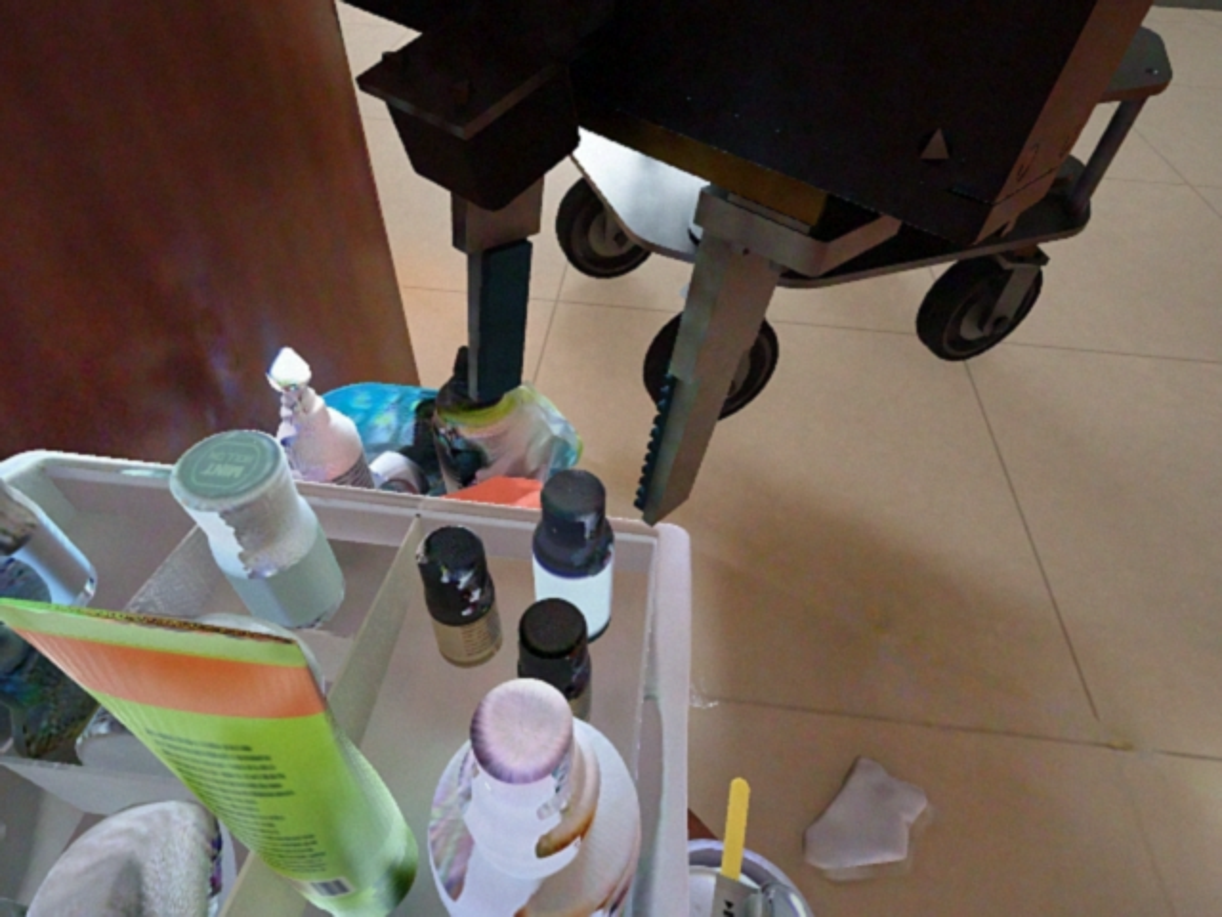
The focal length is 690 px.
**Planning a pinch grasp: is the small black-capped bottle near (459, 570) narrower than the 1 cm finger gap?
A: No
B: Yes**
A

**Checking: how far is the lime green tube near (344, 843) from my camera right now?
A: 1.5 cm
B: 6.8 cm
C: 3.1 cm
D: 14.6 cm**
D

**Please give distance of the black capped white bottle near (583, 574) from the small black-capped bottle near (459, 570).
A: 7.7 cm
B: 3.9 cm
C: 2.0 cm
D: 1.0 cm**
B

